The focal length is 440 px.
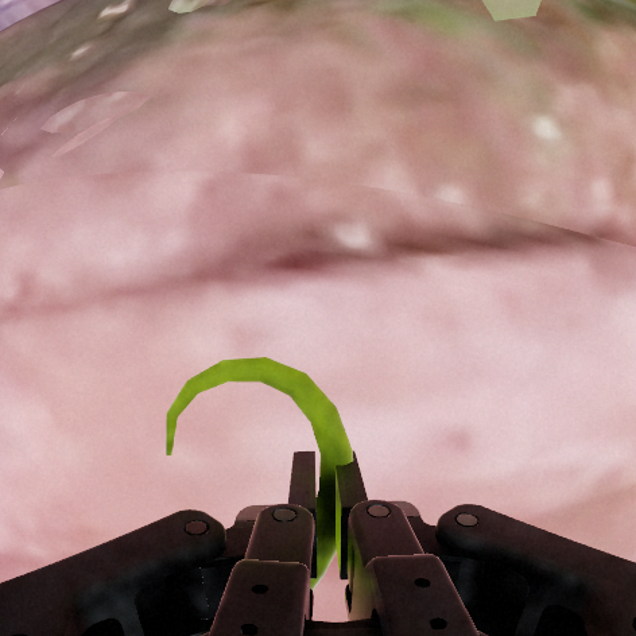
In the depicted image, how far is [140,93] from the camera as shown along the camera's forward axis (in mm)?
149

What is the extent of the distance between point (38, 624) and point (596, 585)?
0.293 feet

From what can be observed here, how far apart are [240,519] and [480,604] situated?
0.059 meters

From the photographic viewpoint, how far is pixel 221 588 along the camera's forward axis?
0.244 ft

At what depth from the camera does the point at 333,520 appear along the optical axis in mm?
114

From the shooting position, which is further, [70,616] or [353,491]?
[353,491]

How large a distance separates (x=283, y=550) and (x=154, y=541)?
2.5 centimetres

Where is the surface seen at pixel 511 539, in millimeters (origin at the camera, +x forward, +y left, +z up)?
(70, -38, -42)

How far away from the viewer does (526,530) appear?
0.072 m

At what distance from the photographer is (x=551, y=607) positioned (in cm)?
6.4

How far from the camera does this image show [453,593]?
51mm

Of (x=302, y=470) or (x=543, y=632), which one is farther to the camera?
(x=302, y=470)

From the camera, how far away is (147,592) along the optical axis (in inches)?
2.79

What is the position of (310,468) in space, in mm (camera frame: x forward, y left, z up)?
(116, 2, -42)

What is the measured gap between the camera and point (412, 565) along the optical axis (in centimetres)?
5.8

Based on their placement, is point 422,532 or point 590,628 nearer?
point 590,628

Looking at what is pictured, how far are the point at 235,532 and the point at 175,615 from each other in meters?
0.024
